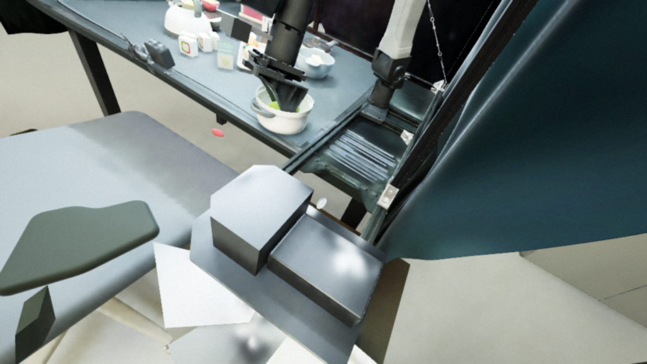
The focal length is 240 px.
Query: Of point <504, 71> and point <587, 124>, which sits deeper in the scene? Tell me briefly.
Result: Checking point <504, 71> against point <587, 124>, the farther from the camera turns out to be point <504, 71>.
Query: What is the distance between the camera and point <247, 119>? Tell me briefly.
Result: Point <247, 119> lies at roughly 504 millimeters from the camera.
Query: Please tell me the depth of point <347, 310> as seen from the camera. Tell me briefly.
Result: The distance from the camera to point <347, 310> is 233 millimeters.
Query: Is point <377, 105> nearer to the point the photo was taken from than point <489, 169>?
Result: No
